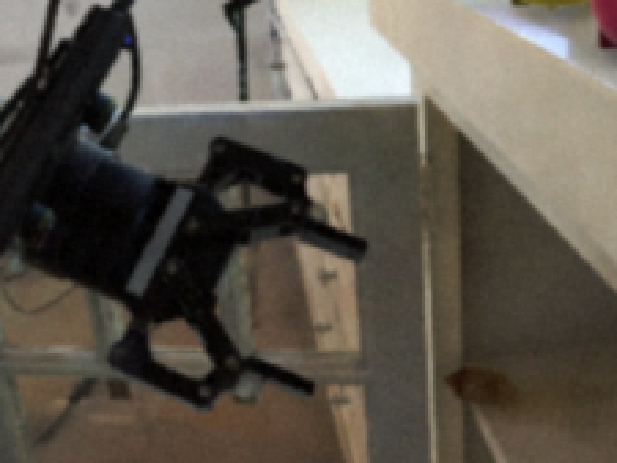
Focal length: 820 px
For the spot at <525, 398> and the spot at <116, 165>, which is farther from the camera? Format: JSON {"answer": "spot at <525, 398>"}
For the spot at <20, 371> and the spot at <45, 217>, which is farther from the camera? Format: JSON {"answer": "spot at <20, 371>"}
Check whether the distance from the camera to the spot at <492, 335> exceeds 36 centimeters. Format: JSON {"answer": true}
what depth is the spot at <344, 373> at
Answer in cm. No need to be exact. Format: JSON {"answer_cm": 77}
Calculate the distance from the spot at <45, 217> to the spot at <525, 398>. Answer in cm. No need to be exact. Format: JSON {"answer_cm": 52}
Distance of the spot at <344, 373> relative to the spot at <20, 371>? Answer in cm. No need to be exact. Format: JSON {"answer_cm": 33}
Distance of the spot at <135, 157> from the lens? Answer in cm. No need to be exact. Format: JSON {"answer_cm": 70}
